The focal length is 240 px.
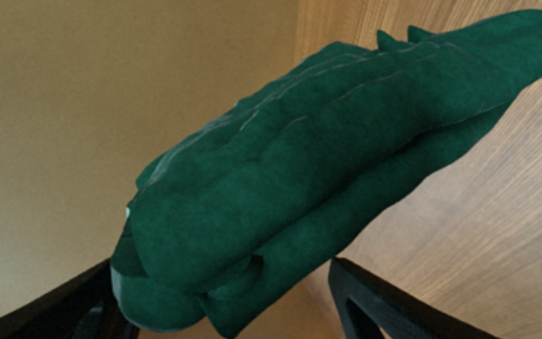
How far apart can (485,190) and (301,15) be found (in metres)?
0.339

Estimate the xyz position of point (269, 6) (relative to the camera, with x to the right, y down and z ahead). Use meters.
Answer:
(-0.011, -0.249, 0.368)

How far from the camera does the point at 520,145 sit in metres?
0.238

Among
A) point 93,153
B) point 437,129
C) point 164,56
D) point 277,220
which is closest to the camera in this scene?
point 277,220

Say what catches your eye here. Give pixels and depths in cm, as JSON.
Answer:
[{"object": "green cloth", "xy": [219, 252], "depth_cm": 5.7}]

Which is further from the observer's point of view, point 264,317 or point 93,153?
point 264,317

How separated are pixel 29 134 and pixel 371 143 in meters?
0.433

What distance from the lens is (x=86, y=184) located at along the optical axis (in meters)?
0.374

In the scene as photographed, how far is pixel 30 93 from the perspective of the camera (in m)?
0.258

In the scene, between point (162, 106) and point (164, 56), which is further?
point (162, 106)

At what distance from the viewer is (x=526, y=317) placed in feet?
0.937

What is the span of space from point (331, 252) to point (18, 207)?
521 millimetres

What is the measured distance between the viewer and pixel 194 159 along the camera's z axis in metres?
0.076

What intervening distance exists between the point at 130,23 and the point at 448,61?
34.0 cm

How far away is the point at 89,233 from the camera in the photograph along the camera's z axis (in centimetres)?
44.1

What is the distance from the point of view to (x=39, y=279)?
44.4cm

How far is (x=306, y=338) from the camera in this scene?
2.475 feet

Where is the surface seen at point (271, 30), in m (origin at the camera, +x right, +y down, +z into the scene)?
(-0.010, -0.227, 0.393)
